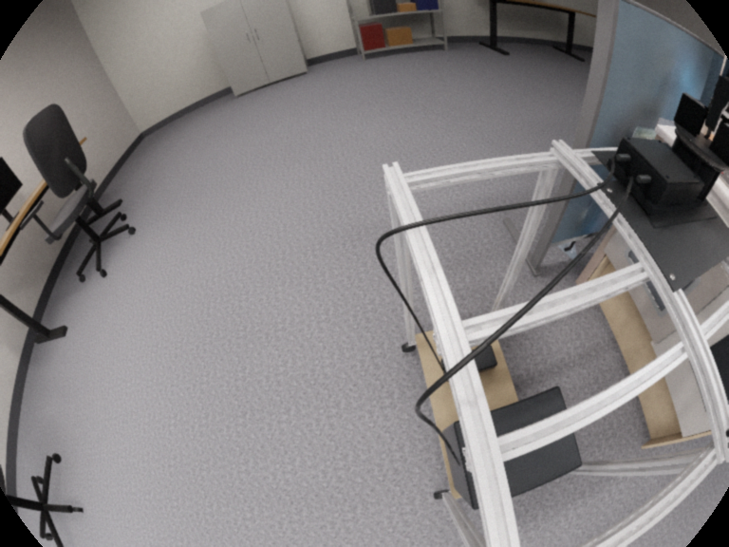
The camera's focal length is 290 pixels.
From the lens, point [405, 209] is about 29.9 centimeters away.
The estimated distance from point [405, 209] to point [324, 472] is 75.4 centimeters.
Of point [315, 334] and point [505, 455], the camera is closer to point [505, 455].
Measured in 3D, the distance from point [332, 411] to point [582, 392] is 76.5 centimeters.
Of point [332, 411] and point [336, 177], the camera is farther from point [336, 177].
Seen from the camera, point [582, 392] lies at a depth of 65.6 centimeters.
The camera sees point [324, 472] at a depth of 68.4 centimeters.
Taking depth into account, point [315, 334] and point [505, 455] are 82.1 centimeters apart.
